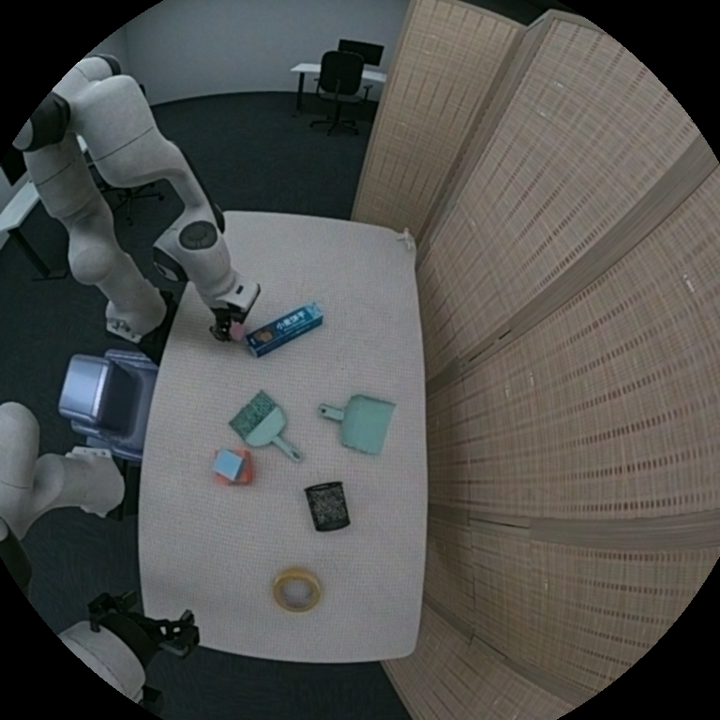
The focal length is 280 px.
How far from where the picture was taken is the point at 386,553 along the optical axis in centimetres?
57.5

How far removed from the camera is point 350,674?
83.0cm

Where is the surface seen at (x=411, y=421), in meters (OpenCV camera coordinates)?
(0.134, 0.161, 0.722)

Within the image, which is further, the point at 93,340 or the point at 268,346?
the point at 93,340

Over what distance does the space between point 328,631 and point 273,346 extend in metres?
0.76

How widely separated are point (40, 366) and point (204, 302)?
2.02 metres

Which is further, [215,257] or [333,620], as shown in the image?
[333,620]

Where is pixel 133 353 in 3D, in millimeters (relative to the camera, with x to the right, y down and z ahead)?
(-1019, -27, 987)

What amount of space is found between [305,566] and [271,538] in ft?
0.34

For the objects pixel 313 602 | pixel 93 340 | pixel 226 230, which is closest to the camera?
pixel 313 602

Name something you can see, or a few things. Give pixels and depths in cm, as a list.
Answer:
- yellow tape roll [307,577]: 48.7 cm
- green hand brush [258,425]: 63.4 cm
- blue cube [227,461]: 49.1 cm
- green dustpan [361,413]: 70.3 cm
- black mesh pen holder [321,528]: 51.8 cm
- blue cracker box [278,328]: 70.6 cm

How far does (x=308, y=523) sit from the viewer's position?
57.5 centimetres

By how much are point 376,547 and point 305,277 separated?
2.562ft

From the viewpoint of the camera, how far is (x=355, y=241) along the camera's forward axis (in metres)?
0.94

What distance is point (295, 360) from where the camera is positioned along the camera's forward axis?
28.60 inches

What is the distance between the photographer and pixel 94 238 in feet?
1.06

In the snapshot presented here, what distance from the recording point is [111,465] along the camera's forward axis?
47.6 centimetres

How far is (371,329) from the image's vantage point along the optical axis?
0.81 m
